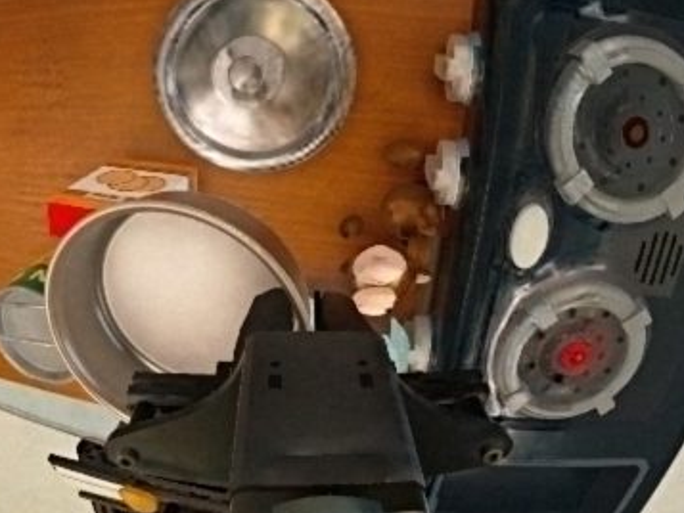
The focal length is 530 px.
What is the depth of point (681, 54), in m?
0.167
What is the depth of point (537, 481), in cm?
30.9
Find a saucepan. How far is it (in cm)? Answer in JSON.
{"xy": [165, 268], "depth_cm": 19.1}
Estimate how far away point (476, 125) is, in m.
0.207
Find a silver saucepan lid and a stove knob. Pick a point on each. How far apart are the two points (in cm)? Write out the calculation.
Silver saucepan lid: pixel (230, 50), depth ≈ 24.0 cm
Stove knob: pixel (435, 177), depth ≈ 22.0 cm
Gap across the image ≈ 11.1 cm
Depth gap = 24.0 − 22.0 = 2.0 cm
Distance = √(gap across the image² + depth gap²) = √(11.1² + 2.0²) = 11.3 cm
